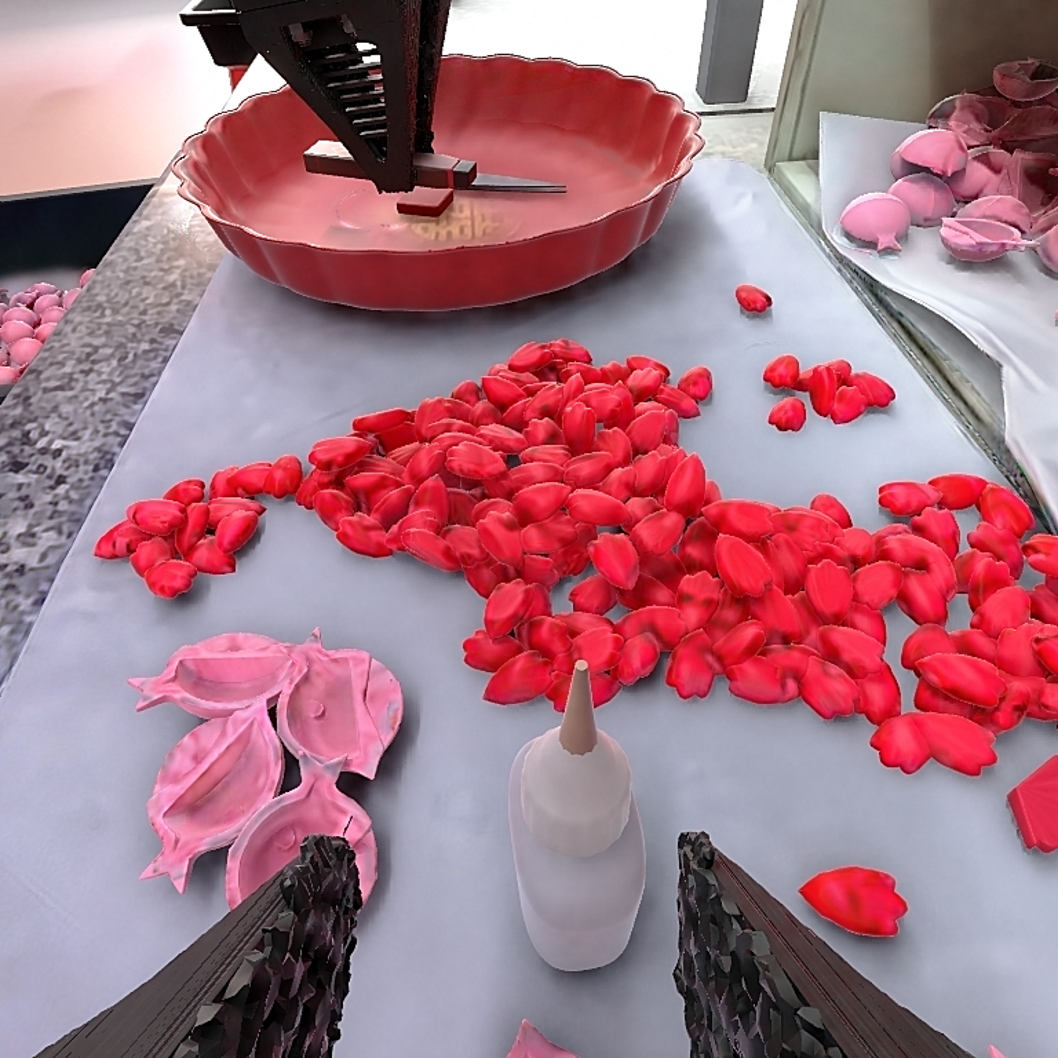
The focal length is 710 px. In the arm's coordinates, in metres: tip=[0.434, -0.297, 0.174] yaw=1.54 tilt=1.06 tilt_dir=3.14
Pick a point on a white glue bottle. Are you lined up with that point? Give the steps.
White glue bottle: at (571, 796)
Going straight down, the gripper lands at: (530, 986)
Gap right in the picture ≈ 0.009 m
Gap up in the picture ≈ 0.013 m
Picture right, in the arm's axes = (cos(yaw), sin(yaw)) = (cos(1.54), sin(1.54)) = (0.031, 1.000)
Picture up, in the arm's axes = (-sin(yaw), cos(yaw)) = (-1.000, 0.031)
Move = gap right × picture right + gap up × picture up = 0.009 × (0.031, 1.000) + 0.013 × (-1.000, 0.031) = (-0.013, 0.009) m
Goal = tip + move = (0.434, -0.297) + (-0.013, 0.009) = (0.421, -0.288) m
Distance to move = √((-0.013)² + 0.009²) = 0.016 m
Lined up (within 0.02 m)? 0.016 < 0.02, so yes
